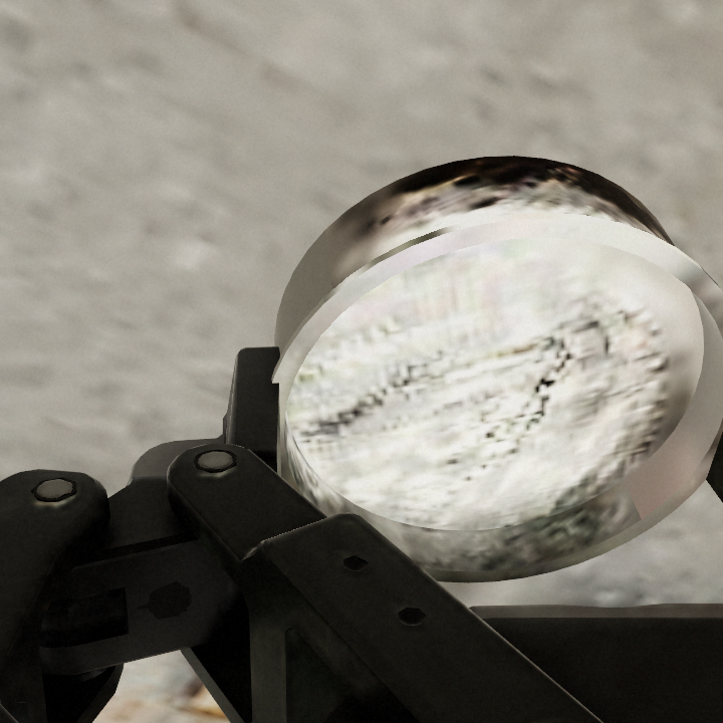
- depth of pixel (650, 285): 15 cm
- pixel (357, 463) distance from viewpoint: 17 cm
- viewer distance to pixel (264, 379): 15 cm
- distance camera to pixel (264, 393): 14 cm
- pixel (533, 372) z-depth: 15 cm
- nearer the camera, pixel (496, 481) or pixel (412, 631): pixel (412, 631)
